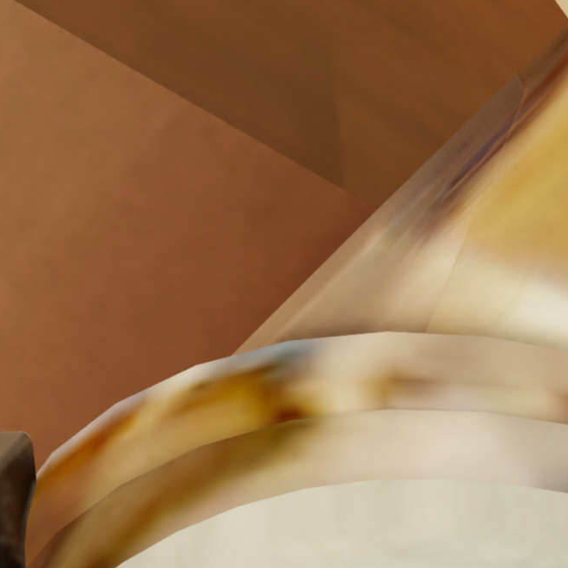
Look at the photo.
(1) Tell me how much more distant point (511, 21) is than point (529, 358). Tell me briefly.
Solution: Close to 392 mm.
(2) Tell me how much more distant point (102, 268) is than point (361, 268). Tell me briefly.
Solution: Close to 101 mm.
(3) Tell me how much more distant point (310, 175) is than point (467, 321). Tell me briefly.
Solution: Close to 90 mm.
